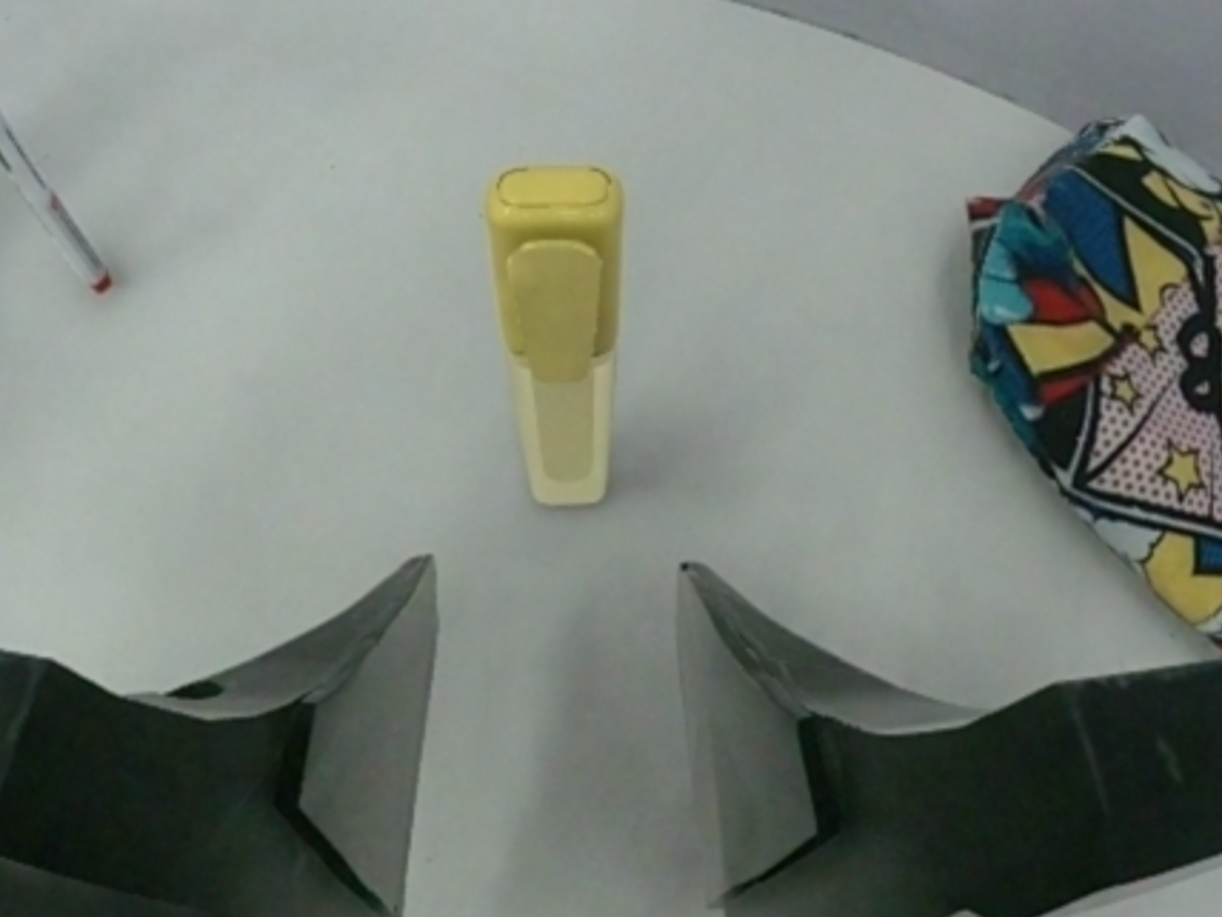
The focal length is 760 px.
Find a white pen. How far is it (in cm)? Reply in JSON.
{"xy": [32, 184], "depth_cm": 20.5}
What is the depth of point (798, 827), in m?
0.07
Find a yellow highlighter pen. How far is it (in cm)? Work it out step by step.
Location: (543, 409)
Endpoints: (519, 426), (610, 423)
Size in pixels = sqrt((610 - 519)**2 + (426 - 423)**2) = 91 px
True size ~ 2.1 cm
Depth = focal length * true size / size in pixels = 760 * 2.1 / 91 = 17.5 cm
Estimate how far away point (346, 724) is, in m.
0.08
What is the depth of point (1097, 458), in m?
0.20
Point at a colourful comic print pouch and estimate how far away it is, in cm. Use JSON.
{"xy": [1214, 367], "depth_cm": 20.9}
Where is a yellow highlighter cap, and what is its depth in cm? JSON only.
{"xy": [575, 218], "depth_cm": 11.7}
